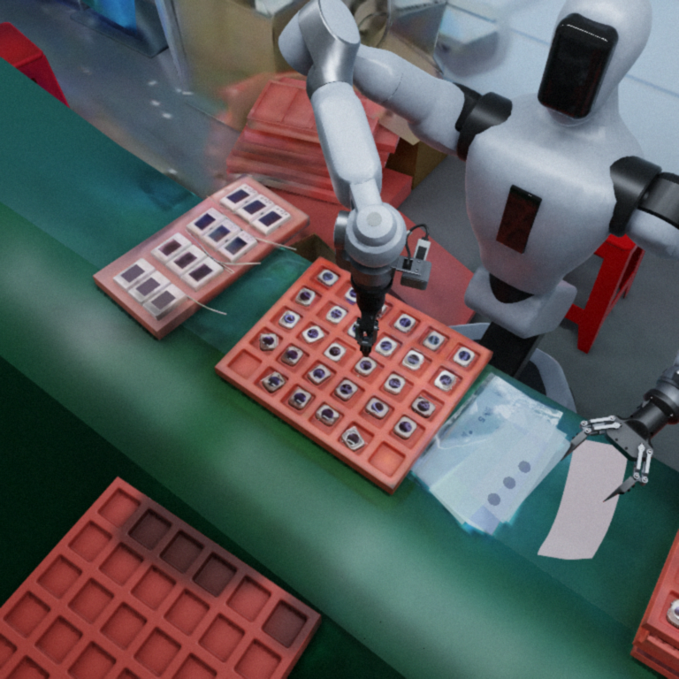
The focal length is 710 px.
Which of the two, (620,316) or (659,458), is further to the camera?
(620,316)

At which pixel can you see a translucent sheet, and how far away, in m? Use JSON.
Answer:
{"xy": [447, 447], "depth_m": 1.442}

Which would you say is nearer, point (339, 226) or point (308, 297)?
point (339, 226)

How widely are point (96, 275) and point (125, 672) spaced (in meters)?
0.88

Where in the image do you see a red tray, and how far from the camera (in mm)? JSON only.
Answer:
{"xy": [247, 364], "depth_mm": 1537}

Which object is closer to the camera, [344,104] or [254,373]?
[344,104]

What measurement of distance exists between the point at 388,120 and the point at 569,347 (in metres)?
1.05

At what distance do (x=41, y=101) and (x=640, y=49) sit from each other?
169.1 centimetres

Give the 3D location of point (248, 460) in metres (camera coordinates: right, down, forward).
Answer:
(-0.183, 0.243, 1.424)

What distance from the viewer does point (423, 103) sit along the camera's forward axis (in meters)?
1.26

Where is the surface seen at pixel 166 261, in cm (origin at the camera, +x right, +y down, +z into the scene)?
(-40.8, -18.4, 166.6)

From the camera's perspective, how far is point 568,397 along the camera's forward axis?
206.0cm

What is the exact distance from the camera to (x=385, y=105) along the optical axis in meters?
1.26

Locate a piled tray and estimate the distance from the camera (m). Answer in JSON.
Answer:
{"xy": [305, 148], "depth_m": 2.703}

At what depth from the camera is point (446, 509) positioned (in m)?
1.37

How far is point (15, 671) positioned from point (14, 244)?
3.339 ft

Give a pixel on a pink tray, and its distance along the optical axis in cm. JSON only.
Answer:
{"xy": [167, 293], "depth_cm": 160.4}

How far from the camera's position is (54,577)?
1.25 metres

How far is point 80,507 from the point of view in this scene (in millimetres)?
1363

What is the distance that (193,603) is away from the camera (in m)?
1.22

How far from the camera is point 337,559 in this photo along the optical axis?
131.1 centimetres
